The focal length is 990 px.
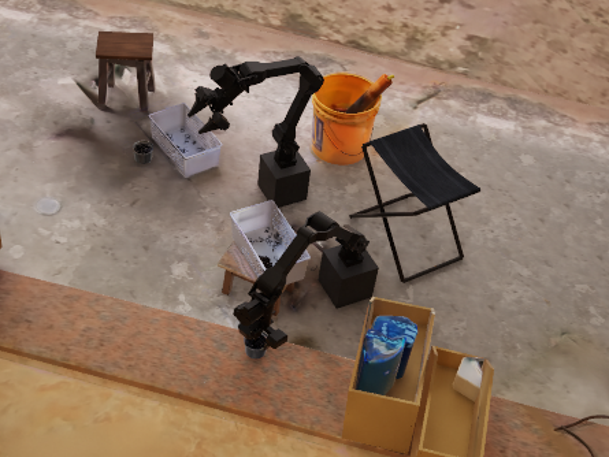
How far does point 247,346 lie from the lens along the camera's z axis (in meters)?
3.044

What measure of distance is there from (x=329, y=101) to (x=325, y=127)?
0.658ft

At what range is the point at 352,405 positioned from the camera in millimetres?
2805

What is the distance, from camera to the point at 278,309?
3.322 m

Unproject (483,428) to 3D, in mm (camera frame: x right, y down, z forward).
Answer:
(494, 552, 2719)

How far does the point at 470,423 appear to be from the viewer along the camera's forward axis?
118.38 inches

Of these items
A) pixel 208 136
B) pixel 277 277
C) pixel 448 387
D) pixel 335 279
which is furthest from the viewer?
pixel 208 136

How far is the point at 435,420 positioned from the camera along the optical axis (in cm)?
300.1

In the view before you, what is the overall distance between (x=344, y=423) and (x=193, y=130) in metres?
1.497

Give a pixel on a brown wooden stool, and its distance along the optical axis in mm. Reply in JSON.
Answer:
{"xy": [117, 54], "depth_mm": 3802}

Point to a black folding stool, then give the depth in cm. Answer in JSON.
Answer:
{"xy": [416, 173], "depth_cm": 337.8}

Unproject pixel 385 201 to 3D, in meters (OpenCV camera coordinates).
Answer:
(0.304, -0.100, 3.738)

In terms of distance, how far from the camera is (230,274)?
3.291 meters

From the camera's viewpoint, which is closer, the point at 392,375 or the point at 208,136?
the point at 392,375

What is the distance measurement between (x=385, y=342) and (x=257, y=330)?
378 millimetres

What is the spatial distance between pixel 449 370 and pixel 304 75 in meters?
1.080

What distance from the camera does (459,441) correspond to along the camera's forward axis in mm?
2959

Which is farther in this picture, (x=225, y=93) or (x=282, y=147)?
(x=282, y=147)

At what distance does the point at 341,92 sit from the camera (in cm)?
391.2

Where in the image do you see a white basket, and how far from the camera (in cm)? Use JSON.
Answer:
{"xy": [175, 119], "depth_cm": 390.2}
